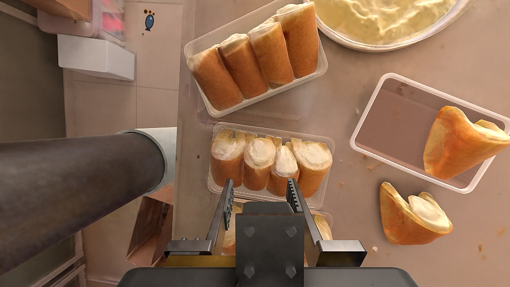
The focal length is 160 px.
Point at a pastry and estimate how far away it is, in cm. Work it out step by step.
Location: (215, 78)
Opposite edges: (200, 88), (228, 73)
Size in the image = √((228 − 200)² + (88 − 73)²) = 32 px
True size ≈ 5.0 cm
Distance = focal length × true size / size in the image = 160 × 5.0 / 32 = 25.0 cm
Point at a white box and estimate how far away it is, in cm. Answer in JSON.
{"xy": [87, 50], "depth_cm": 101.0}
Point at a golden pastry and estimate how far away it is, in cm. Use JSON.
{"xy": [404, 229], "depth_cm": 25.3}
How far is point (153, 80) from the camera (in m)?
1.217
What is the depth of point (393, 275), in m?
0.072
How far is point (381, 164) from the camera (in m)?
0.288
